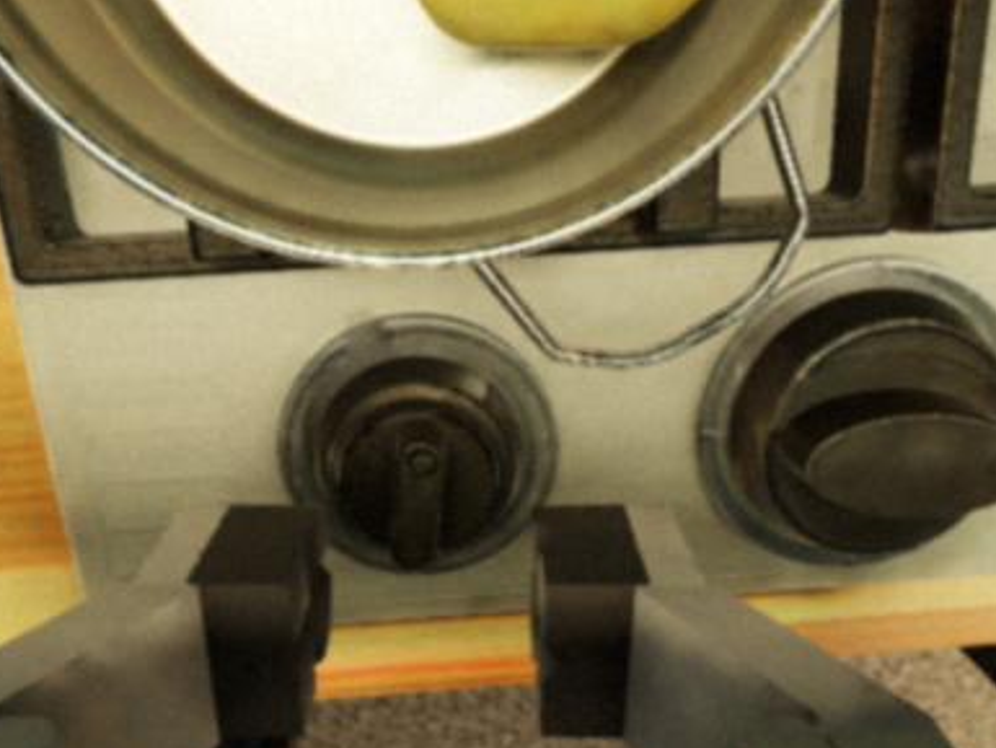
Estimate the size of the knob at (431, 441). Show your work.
Real size ≈ 3.5 cm
Endpoints: (345, 527), (490, 383)
Size in the image = √((490 − 345)² + (527 − 383)²) = 204 px
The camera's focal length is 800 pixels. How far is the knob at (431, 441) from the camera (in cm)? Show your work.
Depth = focal length × real size ÷ size in the image = 800 × 3.5 ÷ 204 = 13.7 cm
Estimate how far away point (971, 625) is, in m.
0.18
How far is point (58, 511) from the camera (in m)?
0.16
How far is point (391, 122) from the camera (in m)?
0.11
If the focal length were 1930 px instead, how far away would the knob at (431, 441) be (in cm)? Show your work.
Depth = focal length × real size ÷ size in the image = 1930 × 3.5 ÷ 204 = 33.1 cm
